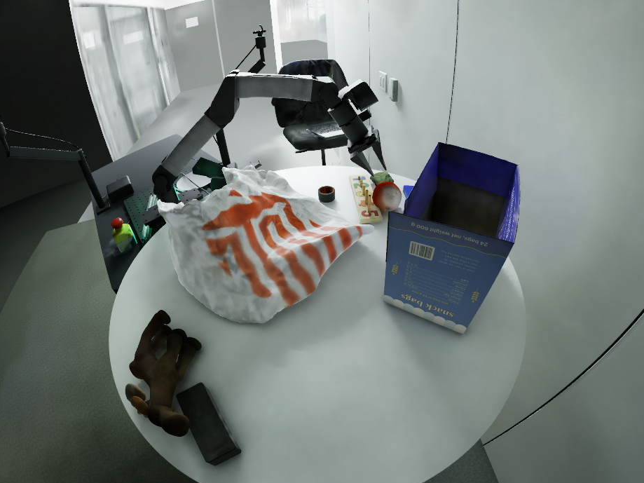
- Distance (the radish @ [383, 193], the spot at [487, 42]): 0.642 m
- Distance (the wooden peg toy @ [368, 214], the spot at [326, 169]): 0.288 m
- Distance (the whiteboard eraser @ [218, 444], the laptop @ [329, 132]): 1.832 m
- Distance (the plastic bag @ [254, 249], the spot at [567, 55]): 0.857 m
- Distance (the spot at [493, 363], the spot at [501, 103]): 0.775 m
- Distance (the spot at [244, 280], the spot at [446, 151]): 0.458 m
